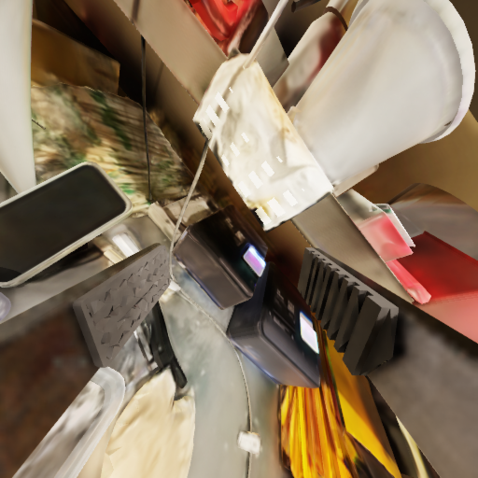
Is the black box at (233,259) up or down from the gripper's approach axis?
Down.
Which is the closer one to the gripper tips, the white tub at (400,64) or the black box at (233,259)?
The white tub.
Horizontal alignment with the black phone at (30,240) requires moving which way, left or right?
Left.
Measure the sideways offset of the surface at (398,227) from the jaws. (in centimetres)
Right by 11.1 centimetres.
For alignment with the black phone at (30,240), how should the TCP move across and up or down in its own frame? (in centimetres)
Left by 22.5 centimetres, down by 1.2 centimetres.
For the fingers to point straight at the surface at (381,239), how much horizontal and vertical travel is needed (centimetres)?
Right by 10.4 centimetres, up by 0.5 centimetres.
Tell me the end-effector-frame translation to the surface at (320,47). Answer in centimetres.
Right by 9.4 centimetres, up by 19.4 centimetres, forward by 15.0 centimetres.
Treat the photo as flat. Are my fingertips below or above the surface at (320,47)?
Below.
